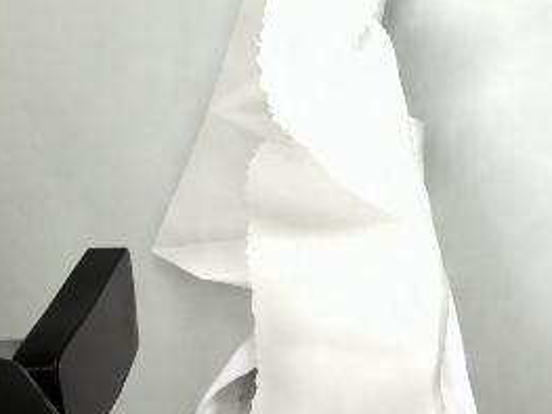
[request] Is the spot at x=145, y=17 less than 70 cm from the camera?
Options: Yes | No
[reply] Yes
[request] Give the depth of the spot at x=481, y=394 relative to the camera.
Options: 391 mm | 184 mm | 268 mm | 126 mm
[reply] 268 mm
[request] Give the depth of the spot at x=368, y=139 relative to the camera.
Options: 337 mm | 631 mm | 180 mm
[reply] 180 mm
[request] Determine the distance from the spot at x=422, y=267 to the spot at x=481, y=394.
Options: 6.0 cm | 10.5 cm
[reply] 10.5 cm
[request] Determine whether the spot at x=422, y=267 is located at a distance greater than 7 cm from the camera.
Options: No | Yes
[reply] Yes
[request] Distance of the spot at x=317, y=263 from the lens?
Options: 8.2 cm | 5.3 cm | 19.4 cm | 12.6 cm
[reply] 19.4 cm
